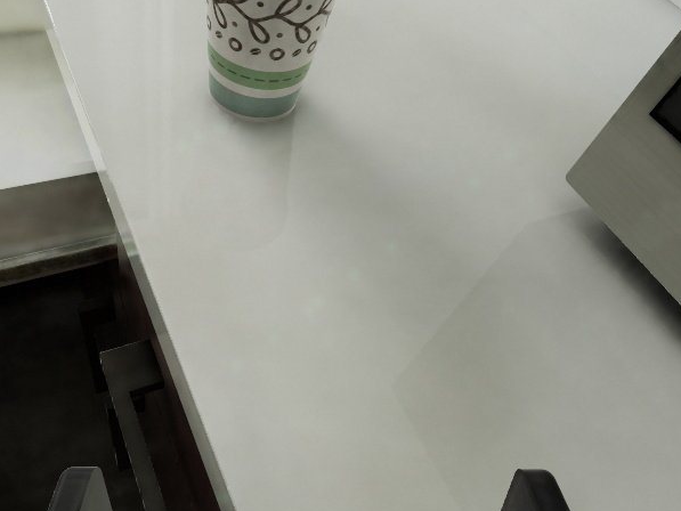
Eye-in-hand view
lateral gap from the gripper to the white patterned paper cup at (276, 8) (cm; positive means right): -0.4
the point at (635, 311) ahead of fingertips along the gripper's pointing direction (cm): 17.4
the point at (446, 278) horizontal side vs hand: right
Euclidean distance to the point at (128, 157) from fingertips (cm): 24.6
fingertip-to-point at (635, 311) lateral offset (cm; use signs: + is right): 20.5
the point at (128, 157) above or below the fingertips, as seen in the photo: above
